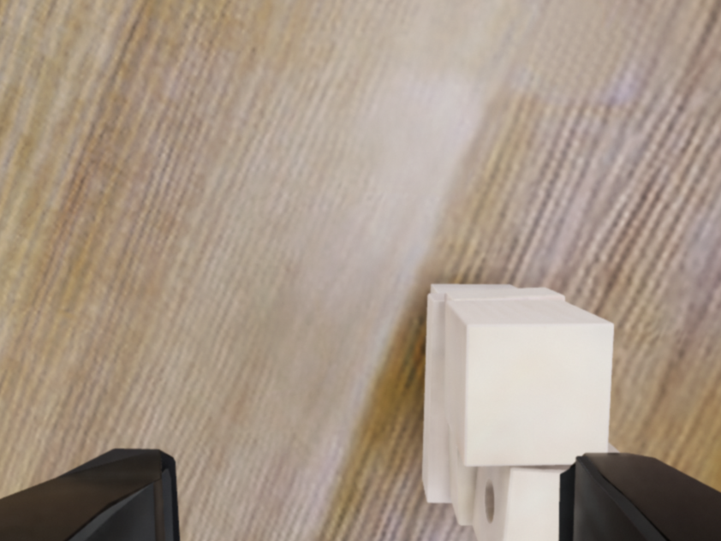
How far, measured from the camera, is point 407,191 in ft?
0.65

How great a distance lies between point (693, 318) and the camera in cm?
19.9

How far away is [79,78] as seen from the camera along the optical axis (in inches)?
7.75

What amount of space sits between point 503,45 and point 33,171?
170 mm

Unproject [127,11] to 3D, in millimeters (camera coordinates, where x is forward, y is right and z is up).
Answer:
(194, -79, 88)

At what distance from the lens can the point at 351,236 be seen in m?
0.20

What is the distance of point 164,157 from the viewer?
0.652 feet

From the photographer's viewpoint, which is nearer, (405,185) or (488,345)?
(488,345)

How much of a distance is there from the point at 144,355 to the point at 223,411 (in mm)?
35

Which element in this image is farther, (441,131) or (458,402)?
(441,131)

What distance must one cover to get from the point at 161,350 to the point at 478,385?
0.447 ft

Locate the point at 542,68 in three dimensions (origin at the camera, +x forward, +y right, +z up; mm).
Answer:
(191, 64, 71)

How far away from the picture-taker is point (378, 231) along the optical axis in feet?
0.65

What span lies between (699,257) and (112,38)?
0.22m

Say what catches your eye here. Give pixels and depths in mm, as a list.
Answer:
- plain wooden cube [508, 352]: 109 mm

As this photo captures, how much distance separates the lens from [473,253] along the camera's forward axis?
0.20 meters

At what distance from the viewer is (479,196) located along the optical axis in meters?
0.20
